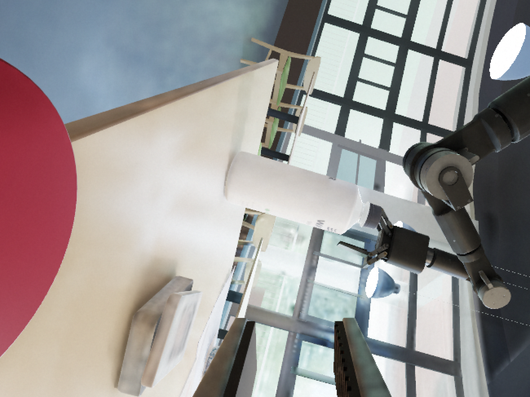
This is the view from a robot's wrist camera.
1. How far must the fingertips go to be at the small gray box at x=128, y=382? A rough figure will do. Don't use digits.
seventeen centimetres
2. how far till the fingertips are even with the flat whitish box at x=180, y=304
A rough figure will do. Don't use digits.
eleven centimetres
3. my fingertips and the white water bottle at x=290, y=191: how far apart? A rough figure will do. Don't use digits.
thirty centimetres
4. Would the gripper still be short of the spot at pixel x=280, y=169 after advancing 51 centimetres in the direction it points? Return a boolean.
false
